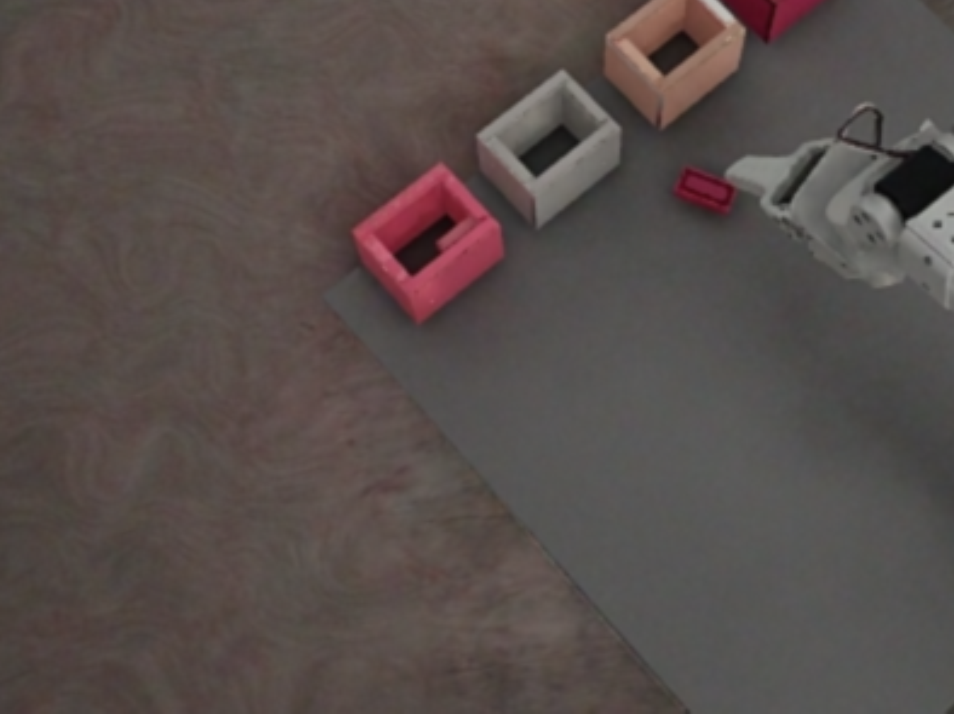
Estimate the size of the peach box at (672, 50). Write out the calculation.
Actual size ~ 7.7 cm
Endpoints: (622, 91), (726, 7)
Size in pixels = sqrt((726 - 622)**2 + (91 - 7)**2) = 134 px
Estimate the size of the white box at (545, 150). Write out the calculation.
Actual size ~ 7.5 cm
Endpoints: (498, 188), (600, 107)
Size in pixels = sqrt((600 - 498)**2 + (188 - 107)**2) = 130 px
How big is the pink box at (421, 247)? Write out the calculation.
Actual size ~ 6.9 cm
Endpoints: (380, 281), (479, 202)
Size in pixels = sqrt((479 - 380)**2 + (281 - 202)**2) = 127 px
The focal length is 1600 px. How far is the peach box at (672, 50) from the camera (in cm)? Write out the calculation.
Distance from the camera = focal length * actual size / size in pixels = 1600 * 7.7 / 134 = 91.9 cm
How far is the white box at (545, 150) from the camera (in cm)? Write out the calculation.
Distance from the camera = focal length * actual size / size in pixels = 1600 * 7.5 / 130 = 92.3 cm
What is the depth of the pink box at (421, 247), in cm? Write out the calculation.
Distance from the camera = focal length * actual size / size in pixels = 1600 * 6.9 / 127 = 86.9 cm
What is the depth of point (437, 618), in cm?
82.7
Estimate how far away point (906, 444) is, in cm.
86.3
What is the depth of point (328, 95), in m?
0.925
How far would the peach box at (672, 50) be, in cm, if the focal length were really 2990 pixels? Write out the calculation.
Distance from the camera = focal length * actual size / size in pixels = 2990 * 7.7 / 134 = 171.8 cm
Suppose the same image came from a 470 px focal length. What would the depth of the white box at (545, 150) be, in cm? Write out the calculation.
Distance from the camera = focal length * actual size / size in pixels = 470 * 7.5 / 130 = 27.1 cm
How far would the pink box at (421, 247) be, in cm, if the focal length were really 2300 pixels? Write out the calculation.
Distance from the camera = focal length * actual size / size in pixels = 2300 * 6.9 / 127 = 125.0 cm
